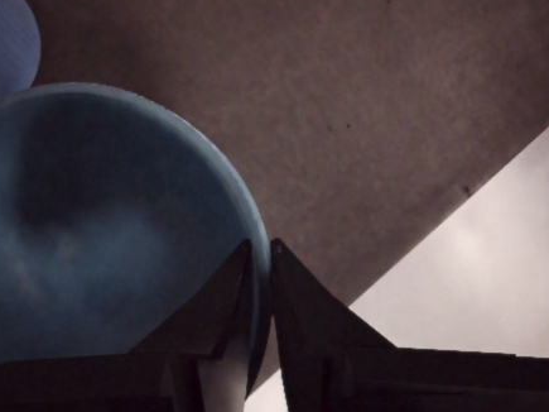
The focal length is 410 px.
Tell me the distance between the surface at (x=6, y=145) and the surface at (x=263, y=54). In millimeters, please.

170 millimeters

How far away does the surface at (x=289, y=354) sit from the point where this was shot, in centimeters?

9.0 centimeters

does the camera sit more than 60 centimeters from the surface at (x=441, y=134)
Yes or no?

no

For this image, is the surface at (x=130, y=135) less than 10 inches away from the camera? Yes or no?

yes

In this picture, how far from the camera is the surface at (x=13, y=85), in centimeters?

17.1 centimeters

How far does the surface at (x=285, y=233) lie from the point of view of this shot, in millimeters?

263 millimeters

